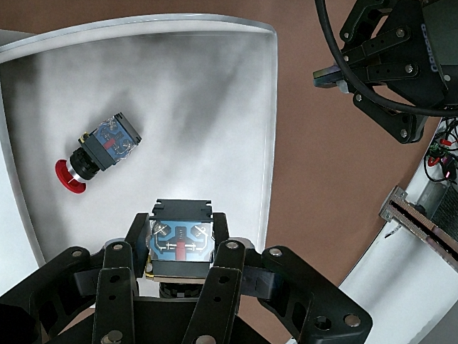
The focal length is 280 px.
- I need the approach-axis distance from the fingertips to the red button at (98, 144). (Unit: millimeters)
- ~73 mm
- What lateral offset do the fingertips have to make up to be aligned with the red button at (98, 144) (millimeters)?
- 76 mm to the left
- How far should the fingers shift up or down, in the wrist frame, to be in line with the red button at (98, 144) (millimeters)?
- 38 mm up
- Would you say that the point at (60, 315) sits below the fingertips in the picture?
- yes
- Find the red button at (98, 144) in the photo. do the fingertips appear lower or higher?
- lower
